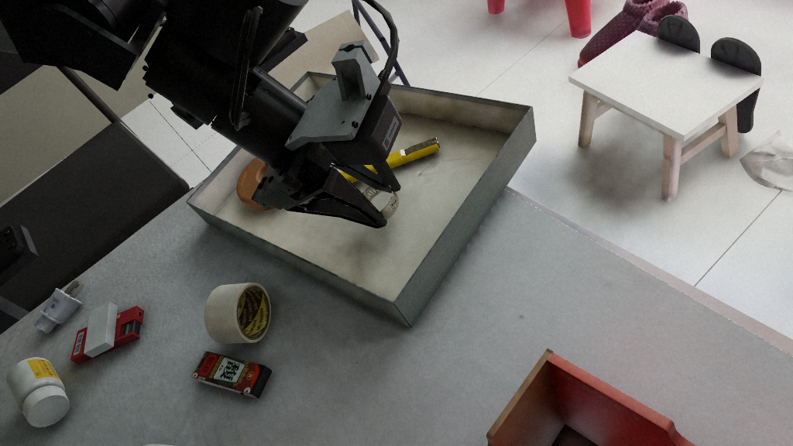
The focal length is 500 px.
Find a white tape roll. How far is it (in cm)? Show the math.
Location: (228, 297)
Opposite edges: (203, 314), (270, 312)
Apparent span = sqrt((270 - 203)**2 + (314 - 312)**2) = 67 px
Physical span ~ 5.7 cm
Depth = focal length * physical span / apparent span = 500 * 5.7 / 67 = 42.5 cm
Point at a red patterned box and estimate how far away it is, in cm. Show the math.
Location: (232, 380)
Opposite edges: (227, 389), (235, 358)
Apparent span = sqrt((235 - 227)**2 + (389 - 358)**2) = 32 px
Physical span ~ 2.5 cm
Depth = focal length * physical span / apparent span = 500 * 2.5 / 32 = 39.1 cm
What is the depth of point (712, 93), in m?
0.885
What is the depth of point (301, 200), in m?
0.383
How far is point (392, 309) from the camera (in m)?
0.368
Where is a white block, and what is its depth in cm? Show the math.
Location: (104, 341)
Opposite edges: (97, 354), (105, 304)
Apparent span = sqrt((105 - 97)**2 + (354 - 304)**2) = 51 px
Physical span ~ 5.1 cm
Depth = focal length * physical span / apparent span = 500 * 5.1 / 51 = 50.0 cm
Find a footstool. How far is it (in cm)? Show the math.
Location: (633, 70)
Opposite edges: (583, 91), (737, 148)
Apparent span = sqrt((737 - 583)**2 + (148 - 91)**2) = 164 px
Physical span ~ 32.7 cm
Depth = focal length * physical span / apparent span = 500 * 32.7 / 164 = 99.7 cm
